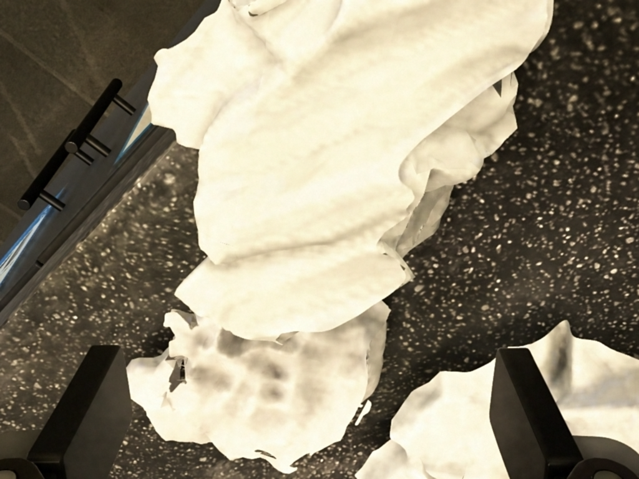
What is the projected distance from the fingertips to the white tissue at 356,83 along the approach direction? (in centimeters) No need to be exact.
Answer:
6 cm.
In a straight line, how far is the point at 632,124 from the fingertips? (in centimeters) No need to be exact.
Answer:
17 cm.
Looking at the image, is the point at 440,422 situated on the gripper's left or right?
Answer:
Right.
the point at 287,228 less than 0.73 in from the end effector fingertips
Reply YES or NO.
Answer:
NO.
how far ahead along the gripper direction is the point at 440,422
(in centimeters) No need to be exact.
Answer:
9 cm.
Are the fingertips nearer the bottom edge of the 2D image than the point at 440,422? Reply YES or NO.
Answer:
NO.
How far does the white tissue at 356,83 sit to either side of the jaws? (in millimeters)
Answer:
Right by 13 mm.
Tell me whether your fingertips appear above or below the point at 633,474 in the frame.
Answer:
Above.
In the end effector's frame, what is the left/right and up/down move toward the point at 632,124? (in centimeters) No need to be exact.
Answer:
Right by 12 cm, up by 3 cm.
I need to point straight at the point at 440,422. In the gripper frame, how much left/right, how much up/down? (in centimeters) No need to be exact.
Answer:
Right by 6 cm, down by 10 cm.
